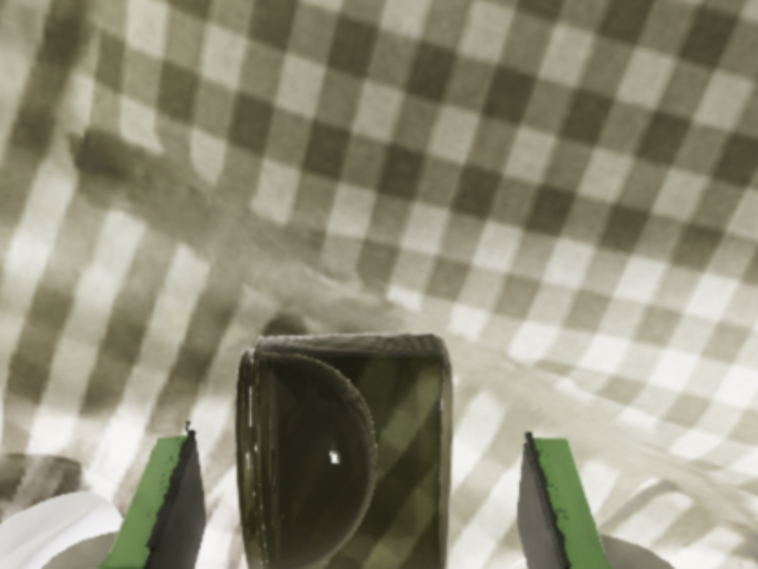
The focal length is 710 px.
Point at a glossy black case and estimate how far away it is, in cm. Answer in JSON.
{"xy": [348, 533], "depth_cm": 16.6}
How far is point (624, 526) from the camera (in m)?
0.209
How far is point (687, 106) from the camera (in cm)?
15.0
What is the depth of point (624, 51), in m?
0.147
